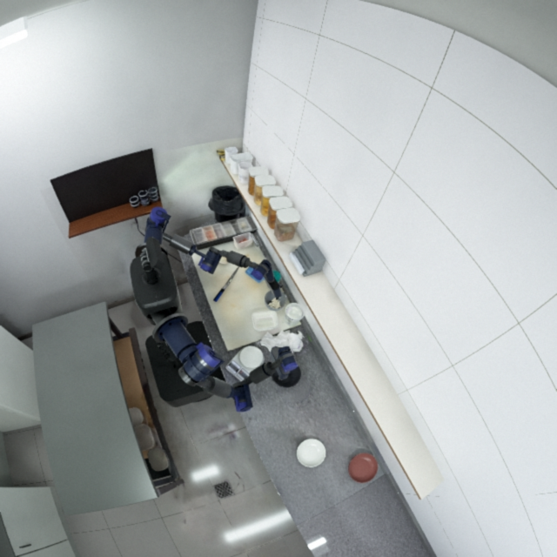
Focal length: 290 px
The camera is separated from the crumpled white sheet located at (x=285, y=338) by 1.7 m.
Of the red bowl located at (x=360, y=462) and the empty rectangular container located at (x=268, y=322), the one farther from the camera is the empty rectangular container.
The straight-line distance between the surface at (x=35, y=249) and the red bowl located at (x=360, y=462) is 2.7 m.
